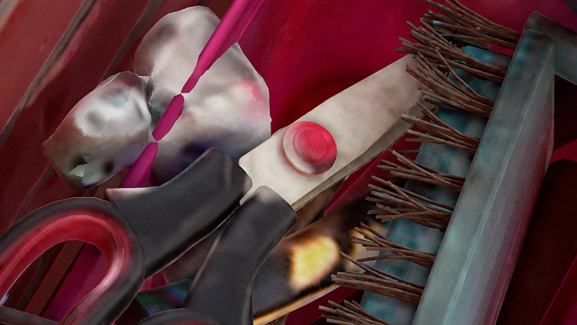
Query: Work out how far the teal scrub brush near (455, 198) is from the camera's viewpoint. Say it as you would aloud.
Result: four hundred eighty-seven millimetres
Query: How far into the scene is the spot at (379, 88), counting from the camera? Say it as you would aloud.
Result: five hundred twenty millimetres
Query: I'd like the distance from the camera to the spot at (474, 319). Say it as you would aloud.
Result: four hundred ninety-five millimetres
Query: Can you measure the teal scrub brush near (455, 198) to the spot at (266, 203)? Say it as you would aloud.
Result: forty-six millimetres
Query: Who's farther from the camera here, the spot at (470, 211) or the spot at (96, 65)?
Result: the spot at (96, 65)
